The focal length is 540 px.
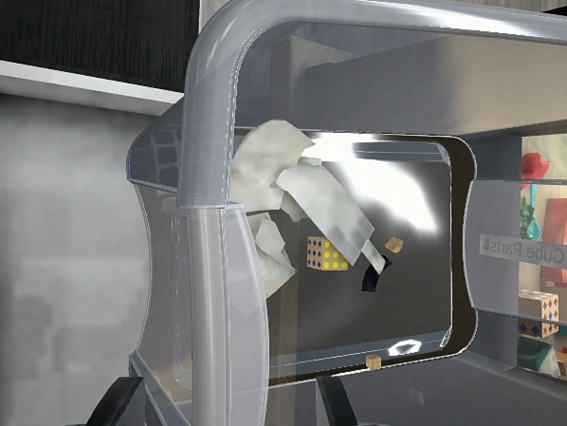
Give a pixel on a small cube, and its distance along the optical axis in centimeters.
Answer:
(318, 257), 50.4 centimeters

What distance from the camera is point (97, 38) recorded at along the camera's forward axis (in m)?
1.273

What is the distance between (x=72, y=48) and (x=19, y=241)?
0.844 metres

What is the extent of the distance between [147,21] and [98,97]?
0.929m

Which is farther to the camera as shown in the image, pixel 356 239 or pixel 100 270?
pixel 100 270

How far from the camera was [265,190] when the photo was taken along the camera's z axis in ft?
1.639

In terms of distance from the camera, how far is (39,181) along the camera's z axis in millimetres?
546

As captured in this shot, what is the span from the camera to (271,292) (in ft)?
1.662

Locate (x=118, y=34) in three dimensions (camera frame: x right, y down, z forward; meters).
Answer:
(-0.409, -0.441, 1.306)

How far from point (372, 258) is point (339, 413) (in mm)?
386

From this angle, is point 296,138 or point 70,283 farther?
point 70,283

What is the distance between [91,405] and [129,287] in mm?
132

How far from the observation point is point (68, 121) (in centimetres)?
56.2

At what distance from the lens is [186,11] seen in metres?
1.428

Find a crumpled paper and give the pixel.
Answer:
[274, 246]

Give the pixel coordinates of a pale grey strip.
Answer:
(323, 190)

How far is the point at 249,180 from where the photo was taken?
1.611 ft

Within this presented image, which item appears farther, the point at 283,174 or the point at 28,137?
the point at 28,137

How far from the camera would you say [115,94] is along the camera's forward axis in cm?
50.5

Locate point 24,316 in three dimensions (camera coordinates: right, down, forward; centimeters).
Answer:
(-26.3, 10.5, 54.3)
